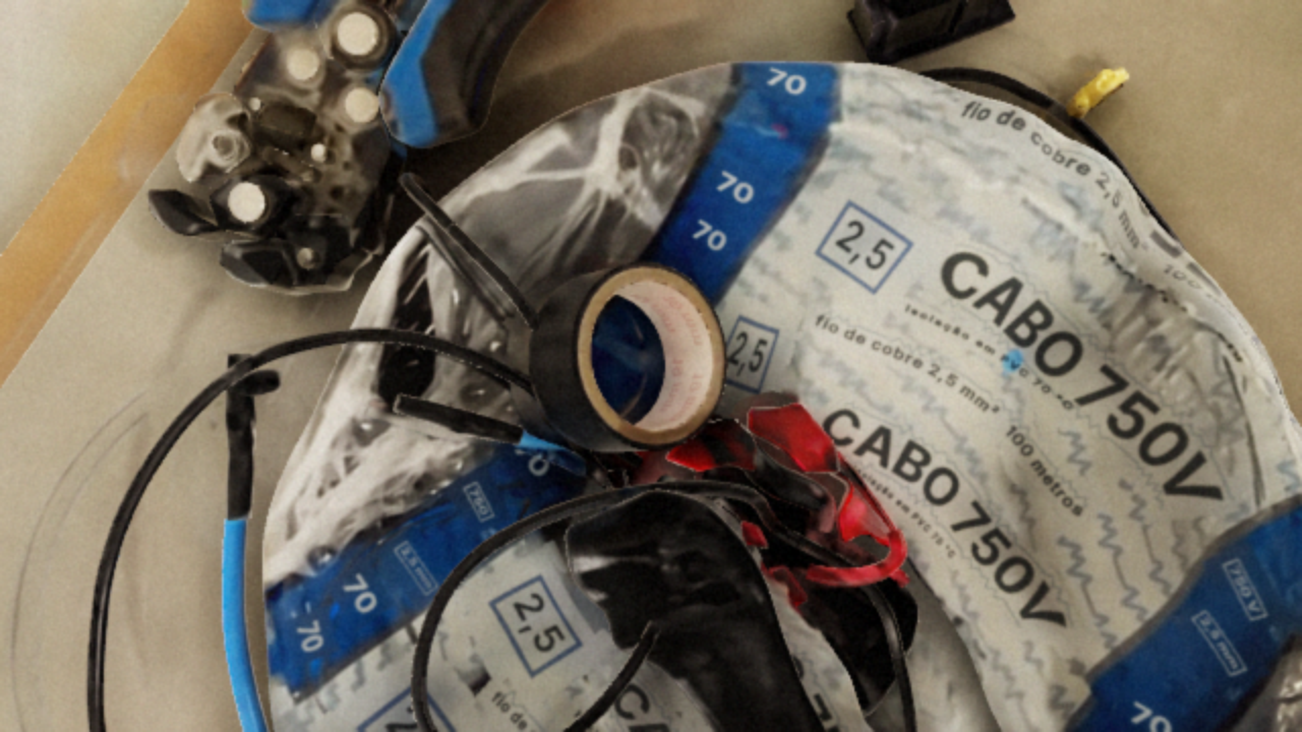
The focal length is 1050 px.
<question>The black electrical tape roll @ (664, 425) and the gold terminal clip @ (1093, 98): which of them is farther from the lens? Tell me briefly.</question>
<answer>The gold terminal clip is farther.</answer>
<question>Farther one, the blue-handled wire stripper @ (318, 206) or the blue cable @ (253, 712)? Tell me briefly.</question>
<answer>I'd go with the blue-handled wire stripper.</answer>
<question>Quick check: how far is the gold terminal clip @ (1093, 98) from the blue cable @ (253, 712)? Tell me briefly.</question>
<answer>243 millimetres</answer>
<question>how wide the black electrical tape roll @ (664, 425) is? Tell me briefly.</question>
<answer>I'd estimate 44 millimetres.</answer>
